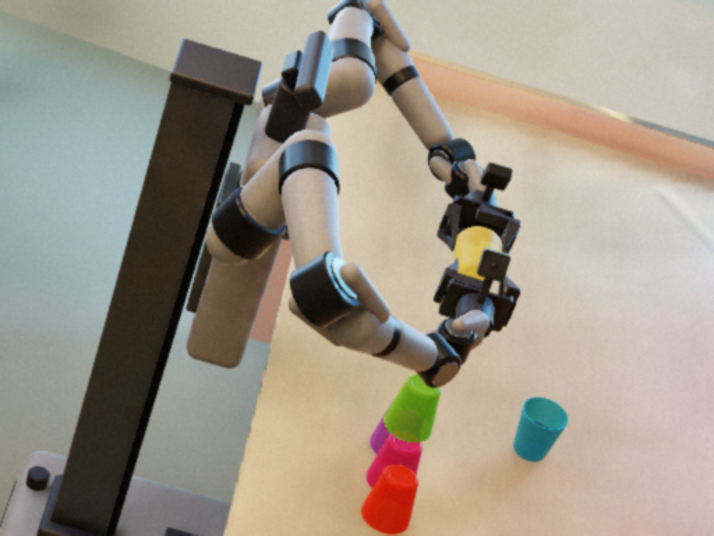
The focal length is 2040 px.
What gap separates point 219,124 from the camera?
304.2 cm

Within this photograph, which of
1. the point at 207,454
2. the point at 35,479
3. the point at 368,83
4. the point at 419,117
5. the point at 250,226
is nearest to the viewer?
the point at 250,226

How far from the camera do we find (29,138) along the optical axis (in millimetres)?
4913

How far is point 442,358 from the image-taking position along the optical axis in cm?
295.3

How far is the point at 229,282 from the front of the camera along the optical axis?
3.165m

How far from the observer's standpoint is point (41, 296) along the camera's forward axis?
4456 millimetres

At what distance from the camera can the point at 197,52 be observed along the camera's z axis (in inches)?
120.38

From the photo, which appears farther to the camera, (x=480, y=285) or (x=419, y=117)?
(x=419, y=117)

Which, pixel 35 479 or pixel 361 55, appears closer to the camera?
pixel 361 55

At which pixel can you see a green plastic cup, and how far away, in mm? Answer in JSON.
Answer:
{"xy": [414, 413], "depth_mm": 3087}

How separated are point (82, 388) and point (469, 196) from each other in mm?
1257

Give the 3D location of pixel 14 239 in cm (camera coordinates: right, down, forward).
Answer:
(-77.2, -6.4, 458.8)

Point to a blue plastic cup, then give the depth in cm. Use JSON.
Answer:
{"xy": [541, 412], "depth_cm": 331.2}

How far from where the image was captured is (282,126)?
3.059 meters

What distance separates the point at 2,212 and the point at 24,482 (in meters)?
1.078

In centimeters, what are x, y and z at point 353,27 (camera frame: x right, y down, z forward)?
(-0.6, -39.1, 330.4)

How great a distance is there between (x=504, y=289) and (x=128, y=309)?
0.600 m

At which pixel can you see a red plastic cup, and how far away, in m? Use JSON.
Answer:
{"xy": [391, 485], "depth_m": 3.028}

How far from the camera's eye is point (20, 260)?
14.878 feet

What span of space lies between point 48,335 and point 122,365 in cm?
107.4
